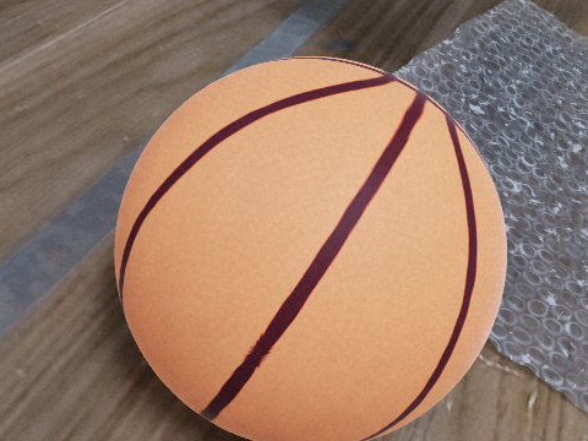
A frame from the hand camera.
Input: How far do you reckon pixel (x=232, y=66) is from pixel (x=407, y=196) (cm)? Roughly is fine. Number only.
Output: 24
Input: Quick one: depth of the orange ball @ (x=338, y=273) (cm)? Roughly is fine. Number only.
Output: 14
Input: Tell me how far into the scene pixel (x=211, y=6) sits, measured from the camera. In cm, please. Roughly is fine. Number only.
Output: 40
